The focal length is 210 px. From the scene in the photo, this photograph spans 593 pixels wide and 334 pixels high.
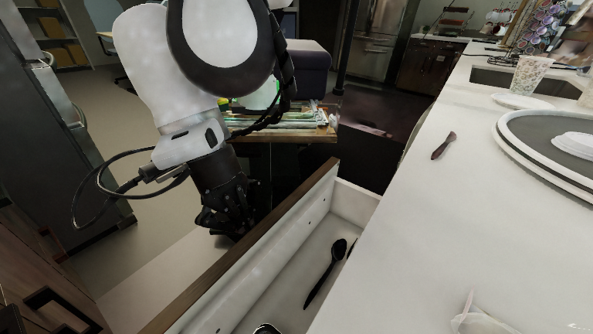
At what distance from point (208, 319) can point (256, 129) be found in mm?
272

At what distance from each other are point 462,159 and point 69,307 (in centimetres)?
84.8

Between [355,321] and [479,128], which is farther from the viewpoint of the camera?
[479,128]

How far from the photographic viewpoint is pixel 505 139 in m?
0.405

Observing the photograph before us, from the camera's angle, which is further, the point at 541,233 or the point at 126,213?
the point at 126,213

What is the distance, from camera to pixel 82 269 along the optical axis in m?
1.048

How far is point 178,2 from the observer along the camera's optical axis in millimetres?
176

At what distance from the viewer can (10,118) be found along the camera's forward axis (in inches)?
29.92

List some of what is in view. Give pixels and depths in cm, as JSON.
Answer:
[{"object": "paper cup", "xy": [530, 73], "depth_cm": 71.3}]

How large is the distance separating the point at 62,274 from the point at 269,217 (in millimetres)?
915

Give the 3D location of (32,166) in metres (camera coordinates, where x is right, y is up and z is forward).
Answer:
(-1.051, 0.002, 0.849)

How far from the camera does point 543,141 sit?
1.334 ft

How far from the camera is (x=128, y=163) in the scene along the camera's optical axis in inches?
69.02

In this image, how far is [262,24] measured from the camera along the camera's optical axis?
0.631 ft

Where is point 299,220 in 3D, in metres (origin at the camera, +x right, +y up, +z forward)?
(0.006, -0.087, 0.346)

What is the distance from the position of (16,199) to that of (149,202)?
600 millimetres

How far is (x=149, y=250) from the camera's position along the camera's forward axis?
3.761ft

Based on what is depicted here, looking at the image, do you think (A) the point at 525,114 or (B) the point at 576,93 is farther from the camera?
(B) the point at 576,93
